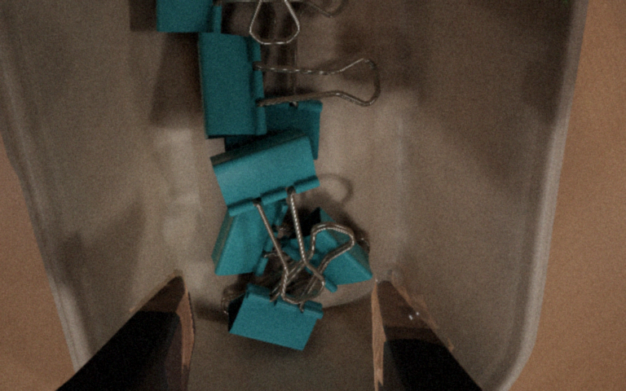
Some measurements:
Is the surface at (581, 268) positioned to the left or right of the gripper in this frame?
right
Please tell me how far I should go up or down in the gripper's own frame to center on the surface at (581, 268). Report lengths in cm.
down: 6.1
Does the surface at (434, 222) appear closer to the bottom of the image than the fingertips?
no
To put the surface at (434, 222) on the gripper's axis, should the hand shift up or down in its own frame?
down
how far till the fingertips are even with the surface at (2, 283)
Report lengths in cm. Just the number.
6.4
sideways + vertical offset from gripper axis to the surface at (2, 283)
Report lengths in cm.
left: 9.0, down: 4.4
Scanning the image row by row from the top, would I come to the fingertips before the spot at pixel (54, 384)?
yes
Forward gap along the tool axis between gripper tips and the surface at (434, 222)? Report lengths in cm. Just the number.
7.1
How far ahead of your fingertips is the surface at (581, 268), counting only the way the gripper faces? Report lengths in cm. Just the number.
9.3
